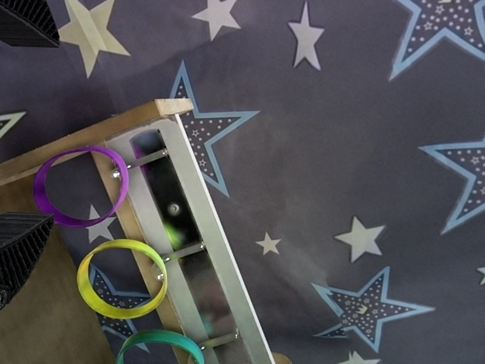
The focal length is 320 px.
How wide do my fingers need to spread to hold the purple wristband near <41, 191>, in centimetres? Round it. 7 centimetres.
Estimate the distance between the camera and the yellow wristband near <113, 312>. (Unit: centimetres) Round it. 26 centimetres.
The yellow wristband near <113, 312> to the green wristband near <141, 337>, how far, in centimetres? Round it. 3 centimetres.
